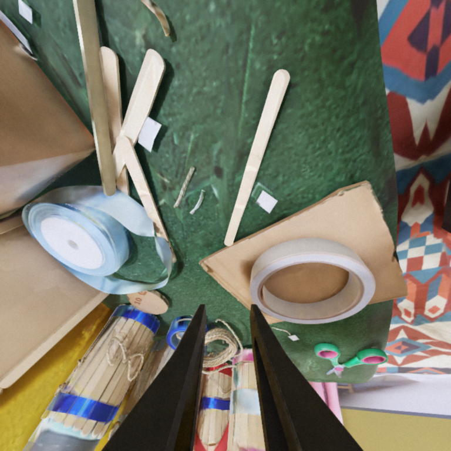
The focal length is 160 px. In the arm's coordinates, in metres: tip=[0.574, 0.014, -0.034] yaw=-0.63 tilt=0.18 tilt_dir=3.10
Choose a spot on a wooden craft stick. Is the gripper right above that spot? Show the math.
Wooden craft stick: pixel (87, 10)
Going straight down, the gripper lands at: (236, 247)
Error right in the picture ≈ -0.078 m
Error up in the picture ≈ 0.140 m
Picture right, in the arm's axes = (cos(yaw), sin(yaw)) = (cos(-0.63), sin(-0.63)) = (0.808, -0.589)
Picture up, in the arm's axes = (-sin(yaw), cos(yaw)) = (0.589, 0.808)
Move = error right × picture right + error up × picture up = -0.078 × (0.808, -0.589) + 0.140 × (0.589, 0.808) = (0.019, 0.159) m
Goal = tip + move = (0.574, 0.014) + (0.019, 0.159) = (0.593, 0.173) m
Distance to move = √(0.019² + 0.159²) = 0.160 m
Lined up (within 0.02 m)? 0.160 ≥ 0.02, so no
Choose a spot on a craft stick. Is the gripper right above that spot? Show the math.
Craft stick: pixel (144, 193)
Going straight down, the gripper lands at: (236, 247)
Error right in the picture ≈ -0.076 m
Error up in the picture ≈ 0.047 m
Picture right, in the arm's axes = (cos(yaw), sin(yaw)) = (cos(-0.63), sin(-0.63)) = (0.808, -0.589)
Picture up, in the arm's axes = (-sin(yaw), cos(yaw)) = (0.589, 0.808)
Move = error right × picture right + error up × picture up = -0.076 × (0.808, -0.589) + 0.047 × (0.589, 0.808) = (-0.034, 0.083) m
Goal = tip + move = (0.574, 0.014) + (-0.034, 0.083) = (0.540, 0.097) m
Distance to move = √((-0.034)² + 0.083²) = 0.090 m
Lined up (within 0.02 m)? 0.090 ≥ 0.02, so no
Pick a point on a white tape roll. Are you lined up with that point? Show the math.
White tape roll: pixel (330, 255)
Going straight down, the gripper lands at: (236, 247)
Error right in the picture ≈ 0.067 m
Error up in the picture ≈ 0.017 m (measured in the arm's xy plane; from this camera angle, the point appears below the landing spot)
Picture right, in the arm's axes = (cos(yaw), sin(yaw)) = (cos(-0.63), sin(-0.63)) = (0.808, -0.589)
Picture up, in the arm's axes = (-sin(yaw), cos(yaw)) = (0.589, 0.808)
Move = error right × picture right + error up × picture up = 0.067 × (0.808, -0.589) + 0.017 × (0.589, 0.808) = (0.064, -0.026) m
Goal = tip + move = (0.574, 0.014) + (0.064, -0.026) = (0.638, -0.012) m
Distance to move = √(0.064² + (-0.026)²) = 0.069 m
Lined up (within 0.02 m)? 0.069 ≥ 0.02, so no
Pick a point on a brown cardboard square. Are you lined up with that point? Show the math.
Brown cardboard square: pixel (356, 218)
Going straight down, the gripper lands at: (236, 247)
Error right in the picture ≈ 0.083 m
Error up in the picture ≈ 0.038 m
Picture right, in the arm's axes = (cos(yaw), sin(yaw)) = (cos(-0.63), sin(-0.63)) = (0.808, -0.589)
Picture up, in the arm's axes = (-sin(yaw), cos(yaw)) = (0.589, 0.808)
Move = error right × picture right + error up × picture up = 0.083 × (0.808, -0.589) + 0.038 × (0.589, 0.808) = (0.089, -0.018) m
Goal = tip + move = (0.574, 0.014) + (0.089, -0.018) = (0.663, -0.004) m
Distance to move = √(0.089² + (-0.018)²) = 0.091 m
Lined up (within 0.02 m)? 0.091 ≥ 0.02, so no
